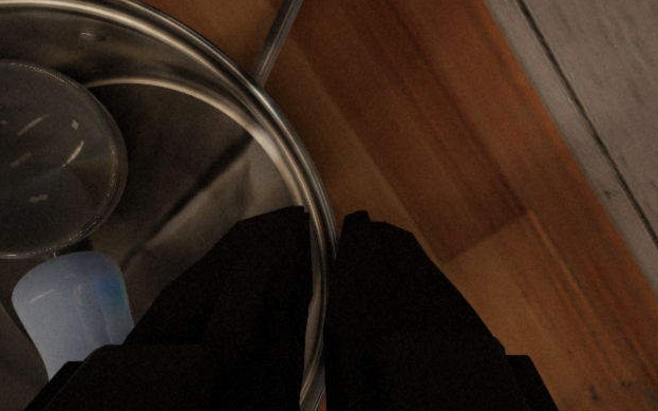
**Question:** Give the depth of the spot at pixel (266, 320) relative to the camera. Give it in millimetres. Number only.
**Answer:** 45

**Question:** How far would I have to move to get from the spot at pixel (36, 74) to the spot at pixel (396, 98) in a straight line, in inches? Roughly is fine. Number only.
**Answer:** 3

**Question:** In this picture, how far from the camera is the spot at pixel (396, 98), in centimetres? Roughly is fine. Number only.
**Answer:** 10

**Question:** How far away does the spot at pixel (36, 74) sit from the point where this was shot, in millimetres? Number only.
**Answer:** 75

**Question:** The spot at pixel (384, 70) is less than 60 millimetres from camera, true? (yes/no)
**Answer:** no

